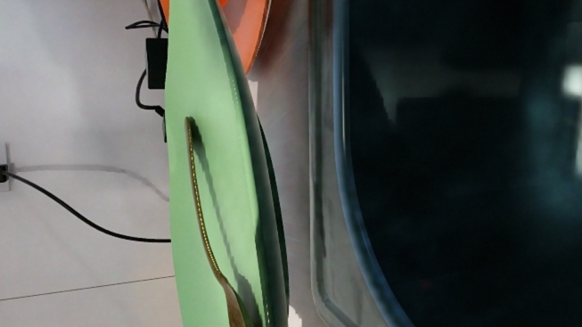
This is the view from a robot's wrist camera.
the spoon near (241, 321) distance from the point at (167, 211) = 84.6 centimetres.
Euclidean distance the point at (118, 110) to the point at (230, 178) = 81.4 centimetres.
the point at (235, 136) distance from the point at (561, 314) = 18.7 centimetres.
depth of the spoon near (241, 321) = 22.5 centimetres.
